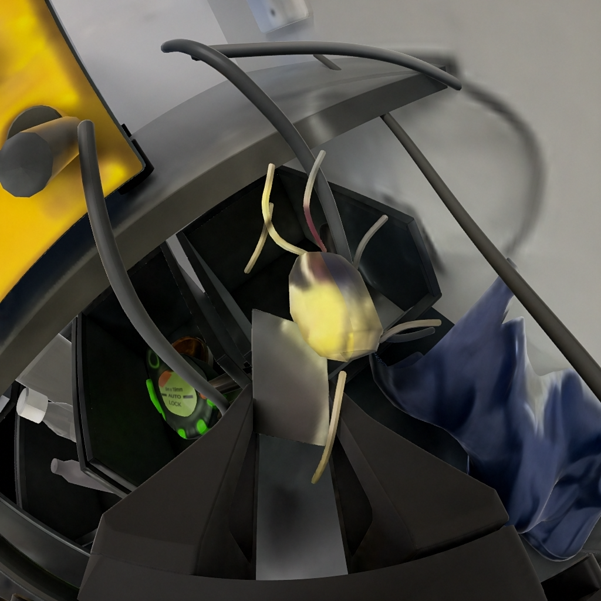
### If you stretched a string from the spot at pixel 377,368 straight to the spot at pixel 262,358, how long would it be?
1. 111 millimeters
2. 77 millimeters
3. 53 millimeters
2. 77 millimeters

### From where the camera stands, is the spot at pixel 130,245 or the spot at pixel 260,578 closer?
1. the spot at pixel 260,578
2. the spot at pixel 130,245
2. the spot at pixel 130,245

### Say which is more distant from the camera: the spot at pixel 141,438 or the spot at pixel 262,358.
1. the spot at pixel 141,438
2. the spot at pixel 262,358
1. the spot at pixel 141,438

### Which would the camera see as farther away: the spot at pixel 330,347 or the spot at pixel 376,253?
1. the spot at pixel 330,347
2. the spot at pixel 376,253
2. the spot at pixel 376,253

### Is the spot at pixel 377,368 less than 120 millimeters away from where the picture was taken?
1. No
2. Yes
1. No

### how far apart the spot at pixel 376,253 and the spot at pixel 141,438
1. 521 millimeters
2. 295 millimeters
2. 295 millimeters

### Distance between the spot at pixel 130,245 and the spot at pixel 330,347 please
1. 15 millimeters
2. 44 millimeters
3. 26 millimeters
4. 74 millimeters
4. 74 millimeters

